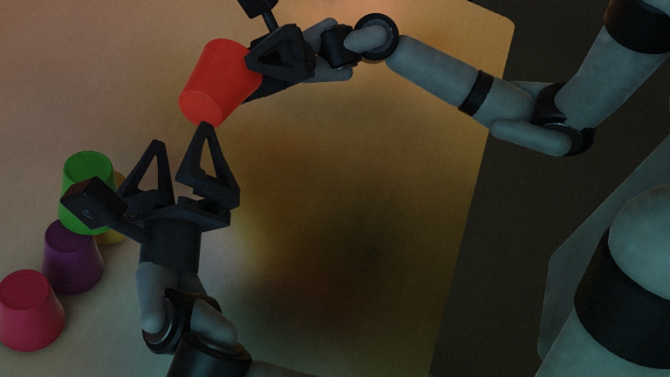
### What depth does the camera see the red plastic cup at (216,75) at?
Around 69.9 cm.

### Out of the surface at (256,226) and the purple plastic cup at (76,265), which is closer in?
That's the purple plastic cup at (76,265).

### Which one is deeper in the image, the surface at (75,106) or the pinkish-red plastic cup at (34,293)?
My answer is the surface at (75,106).

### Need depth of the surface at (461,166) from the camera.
The depth is 113.6 cm.

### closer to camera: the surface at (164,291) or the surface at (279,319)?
The surface at (164,291), by the look of it.

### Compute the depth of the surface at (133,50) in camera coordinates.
Depth: 110.2 cm.

